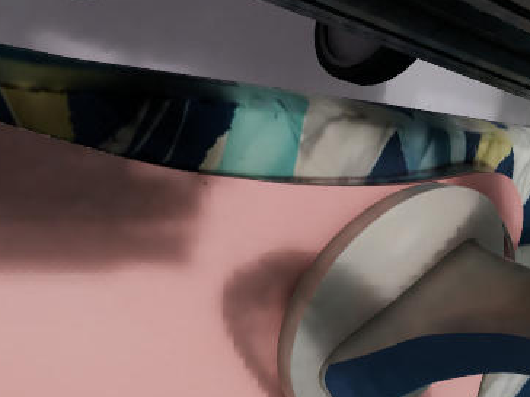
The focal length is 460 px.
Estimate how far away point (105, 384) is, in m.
0.297
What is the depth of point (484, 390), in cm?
48.9
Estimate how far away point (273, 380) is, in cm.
35.3
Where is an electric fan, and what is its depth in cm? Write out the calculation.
Pixel: (420, 272)
Endpoints: (397, 192), (435, 382)
Size in pixels = √((435 - 397)² + (382 - 192)²) = 194 px
Physical size ≈ 13.9 cm
Depth = focal length × physical size / size in pixels = 460 × 13.9 / 194 = 33.0 cm
